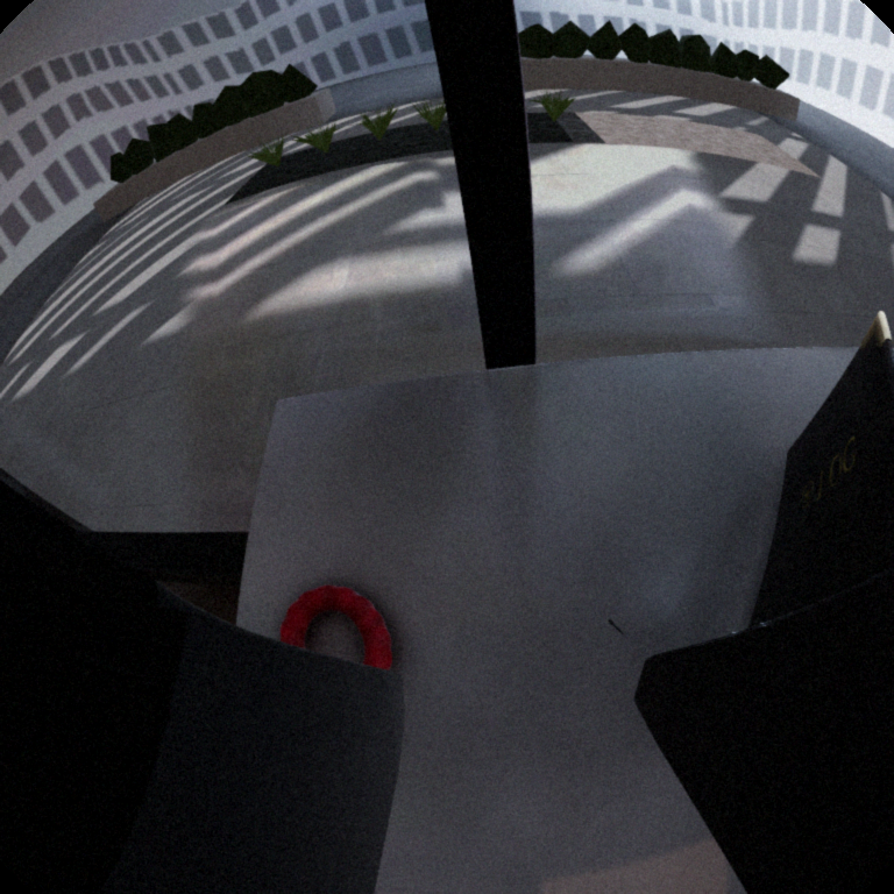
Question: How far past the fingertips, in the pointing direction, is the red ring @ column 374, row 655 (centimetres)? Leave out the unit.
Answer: 13.9

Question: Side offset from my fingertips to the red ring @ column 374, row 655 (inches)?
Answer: 2.3 left

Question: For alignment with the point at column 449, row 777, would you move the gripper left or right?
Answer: left

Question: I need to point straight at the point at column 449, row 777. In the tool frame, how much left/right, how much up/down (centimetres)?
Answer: 1.3 left, 16.4 down

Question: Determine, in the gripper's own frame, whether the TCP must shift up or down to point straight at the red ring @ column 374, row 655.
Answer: down

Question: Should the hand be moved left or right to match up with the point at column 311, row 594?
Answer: left

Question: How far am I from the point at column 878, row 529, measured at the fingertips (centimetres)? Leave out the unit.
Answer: 15.5

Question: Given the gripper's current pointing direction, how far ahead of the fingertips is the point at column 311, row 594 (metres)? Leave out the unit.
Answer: 0.170

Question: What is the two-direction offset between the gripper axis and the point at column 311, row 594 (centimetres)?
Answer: 10.2 left, 7.8 down

